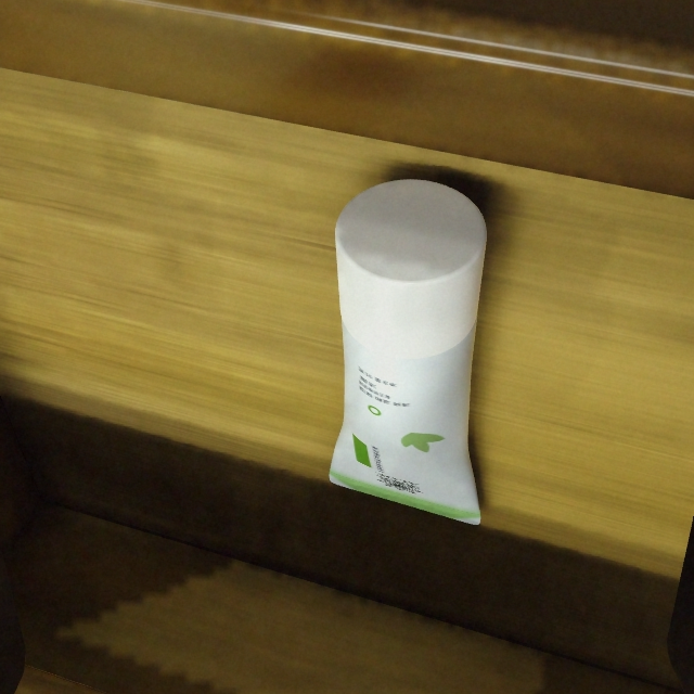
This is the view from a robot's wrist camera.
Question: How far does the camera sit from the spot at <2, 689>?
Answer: 87 millimetres

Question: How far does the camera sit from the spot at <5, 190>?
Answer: 307 millimetres

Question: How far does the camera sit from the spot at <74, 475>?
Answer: 440 millimetres

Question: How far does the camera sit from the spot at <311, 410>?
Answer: 342 millimetres

